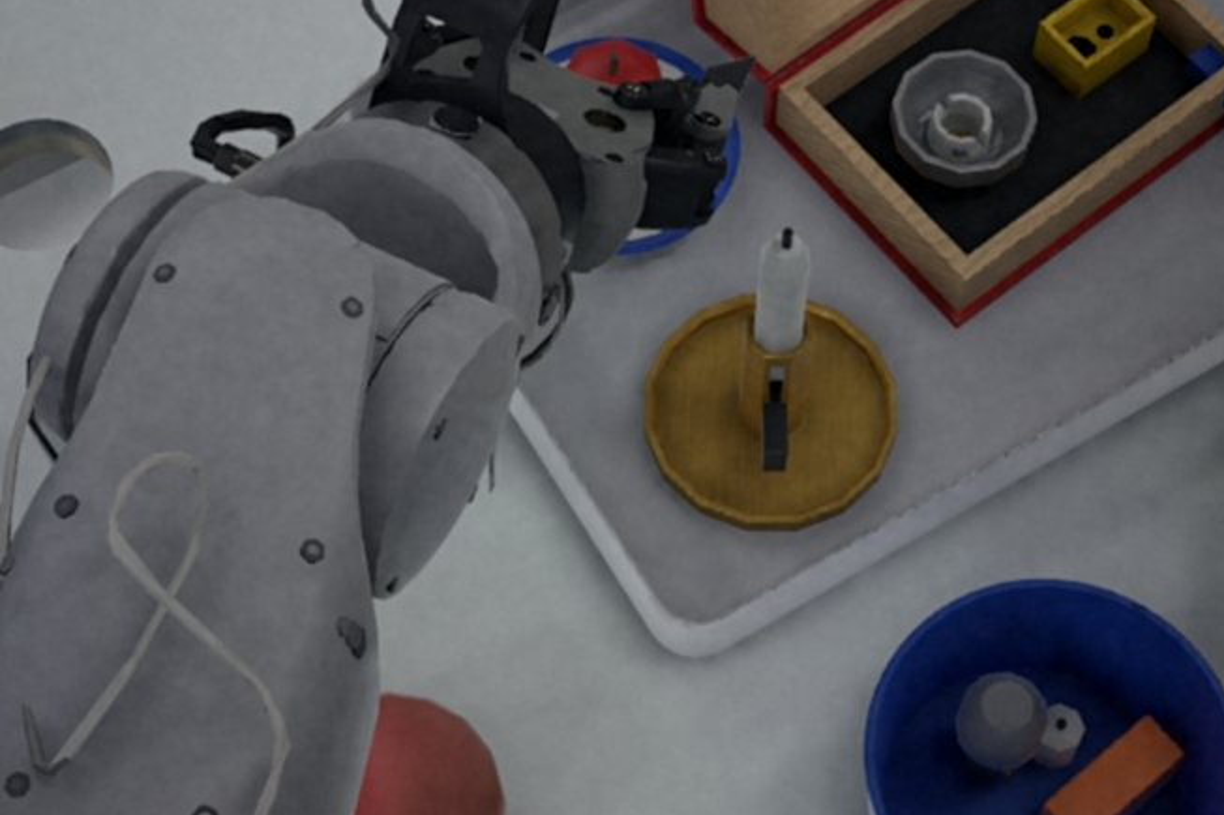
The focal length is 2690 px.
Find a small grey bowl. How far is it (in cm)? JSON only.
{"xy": [947, 66], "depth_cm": 105.2}
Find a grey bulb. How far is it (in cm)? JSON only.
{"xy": [1000, 735], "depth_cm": 89.1}
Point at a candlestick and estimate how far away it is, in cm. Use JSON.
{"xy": [818, 441], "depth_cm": 99.9}
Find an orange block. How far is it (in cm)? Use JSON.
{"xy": [1151, 757], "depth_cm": 91.6}
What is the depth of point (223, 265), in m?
0.60
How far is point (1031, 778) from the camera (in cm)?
94.2
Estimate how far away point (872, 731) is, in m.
0.89
